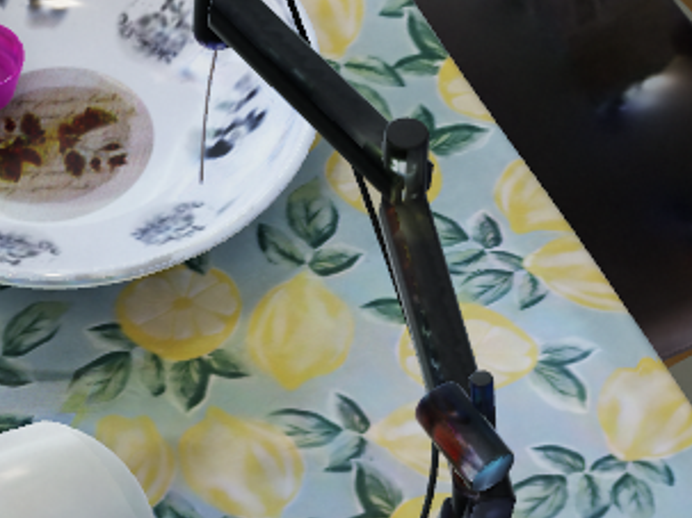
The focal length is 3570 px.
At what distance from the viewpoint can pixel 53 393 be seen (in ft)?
7.140

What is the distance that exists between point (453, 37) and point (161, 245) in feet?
1.962

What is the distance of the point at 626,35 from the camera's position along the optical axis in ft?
9.064

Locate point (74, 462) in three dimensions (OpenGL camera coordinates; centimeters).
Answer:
(-11.7, -8.7, -153.2)

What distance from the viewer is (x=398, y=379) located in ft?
7.207

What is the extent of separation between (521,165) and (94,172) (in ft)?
0.909

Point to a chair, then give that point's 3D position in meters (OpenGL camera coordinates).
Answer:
(588, 1), at (0.189, 0.201, -2.784)

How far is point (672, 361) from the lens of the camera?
2710 mm

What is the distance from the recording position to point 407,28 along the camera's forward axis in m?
2.386

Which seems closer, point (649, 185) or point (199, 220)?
point (199, 220)

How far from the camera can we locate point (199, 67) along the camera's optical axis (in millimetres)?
2327

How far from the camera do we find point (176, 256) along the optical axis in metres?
2.164

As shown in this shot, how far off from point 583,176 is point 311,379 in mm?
530

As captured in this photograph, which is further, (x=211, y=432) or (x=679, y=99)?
(x=679, y=99)

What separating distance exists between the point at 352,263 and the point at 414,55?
0.607ft

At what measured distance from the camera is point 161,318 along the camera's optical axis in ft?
7.276

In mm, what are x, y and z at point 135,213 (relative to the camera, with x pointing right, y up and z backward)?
(-133, 29, -2251)
